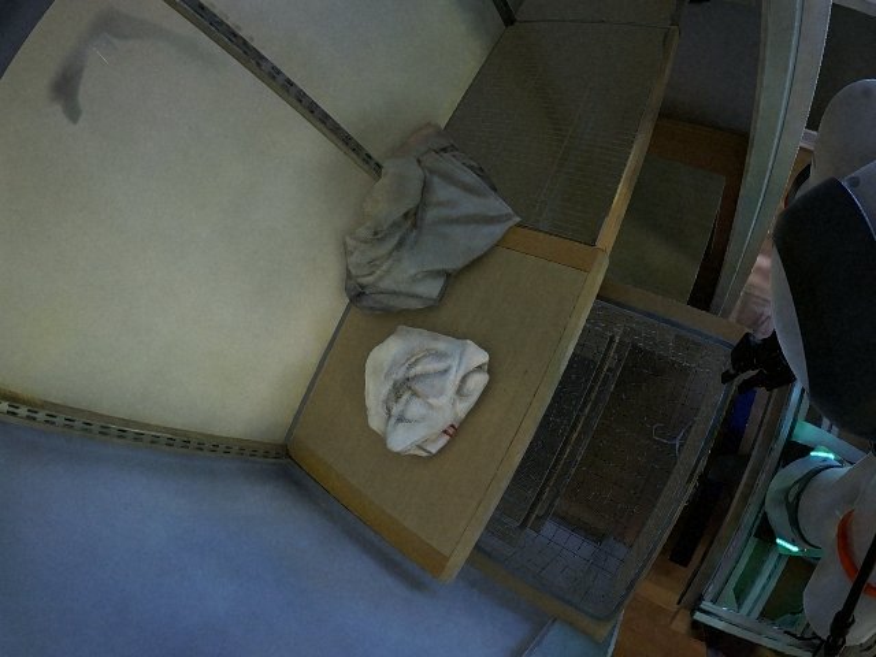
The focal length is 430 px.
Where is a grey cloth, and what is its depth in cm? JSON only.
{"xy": [423, 188], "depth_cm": 73.1}
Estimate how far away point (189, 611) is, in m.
0.345
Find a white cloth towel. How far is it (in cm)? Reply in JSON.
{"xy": [427, 379], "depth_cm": 66.5}
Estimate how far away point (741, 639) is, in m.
0.468
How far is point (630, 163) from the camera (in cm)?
66.1
